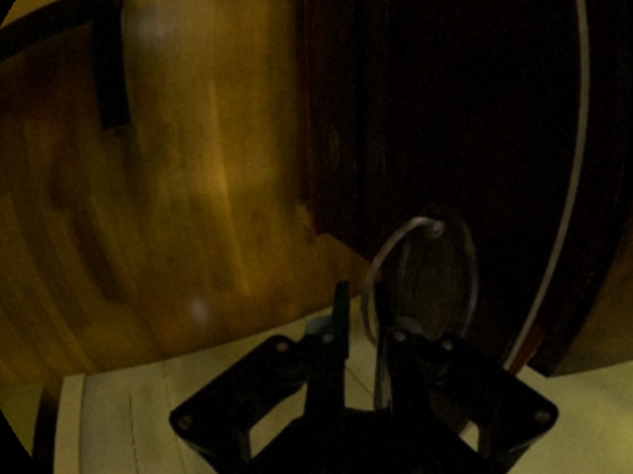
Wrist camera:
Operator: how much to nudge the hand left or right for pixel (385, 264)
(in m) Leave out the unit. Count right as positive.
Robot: 0.016
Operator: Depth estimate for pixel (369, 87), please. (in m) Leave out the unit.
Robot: 0.480
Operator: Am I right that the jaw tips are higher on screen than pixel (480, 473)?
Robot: yes
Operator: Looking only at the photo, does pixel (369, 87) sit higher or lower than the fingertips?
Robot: higher
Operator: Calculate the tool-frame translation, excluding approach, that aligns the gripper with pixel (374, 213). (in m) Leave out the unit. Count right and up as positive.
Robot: [0.038, -0.116]
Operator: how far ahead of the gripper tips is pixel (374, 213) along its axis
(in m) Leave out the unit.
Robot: 0.406
